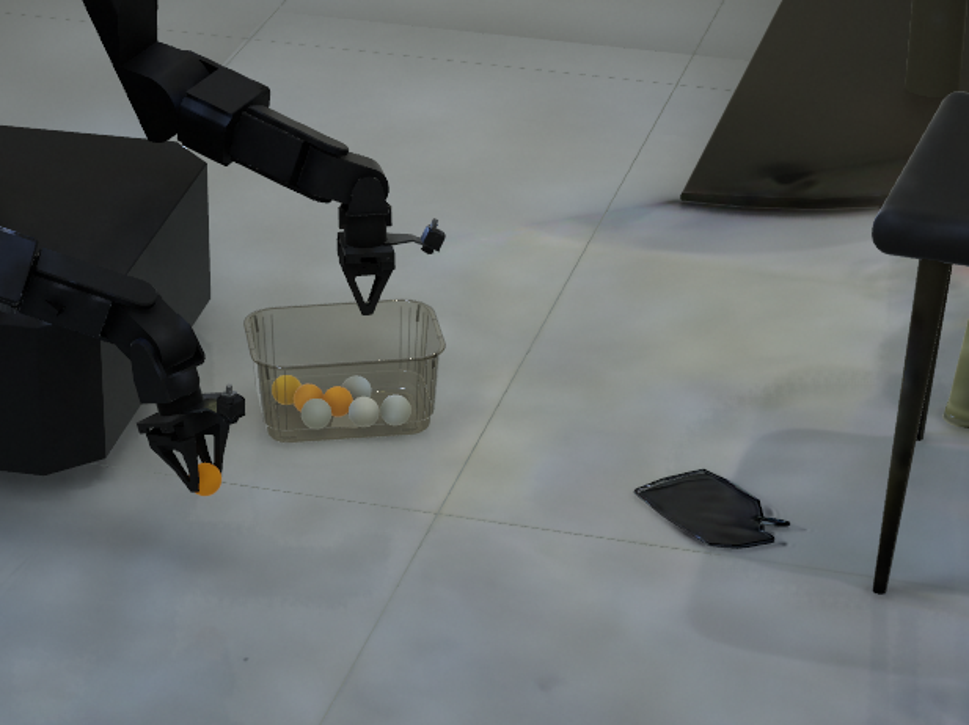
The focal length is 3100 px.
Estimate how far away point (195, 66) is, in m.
4.16
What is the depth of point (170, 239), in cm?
413.8
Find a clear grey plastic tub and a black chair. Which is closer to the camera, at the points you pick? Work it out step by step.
Clear grey plastic tub: pixel (324, 355), depth ≈ 416.9 cm
Black chair: pixel (928, 236), depth ≈ 350.8 cm
Compare the depths: 350.8 < 416.9
Closer to the camera: black chair
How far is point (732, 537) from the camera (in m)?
3.84
